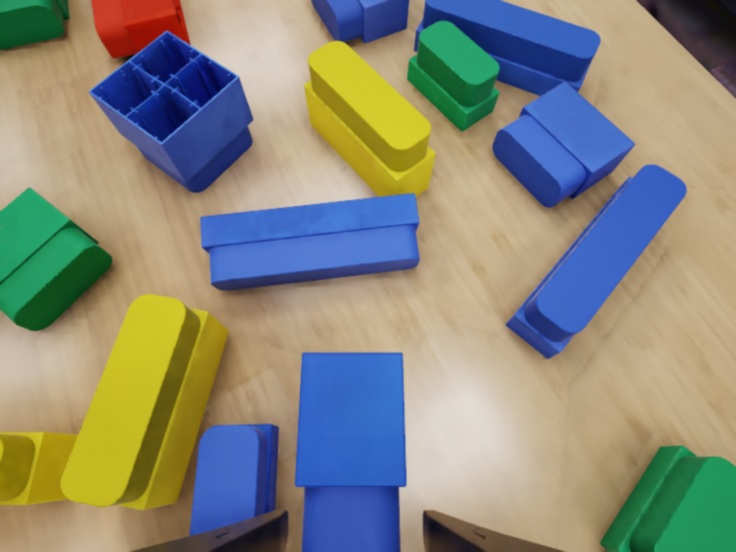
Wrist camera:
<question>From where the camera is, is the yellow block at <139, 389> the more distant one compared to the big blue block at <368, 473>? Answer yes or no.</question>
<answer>Yes.</answer>
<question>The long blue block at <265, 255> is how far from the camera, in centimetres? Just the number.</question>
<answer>26.1</answer>
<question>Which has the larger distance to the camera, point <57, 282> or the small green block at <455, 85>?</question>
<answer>small green block at <455, 85></answer>
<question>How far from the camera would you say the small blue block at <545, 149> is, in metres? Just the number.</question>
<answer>0.286</answer>
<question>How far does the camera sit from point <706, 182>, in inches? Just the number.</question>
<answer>12.3</answer>
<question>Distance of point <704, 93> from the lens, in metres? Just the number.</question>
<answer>0.341</answer>
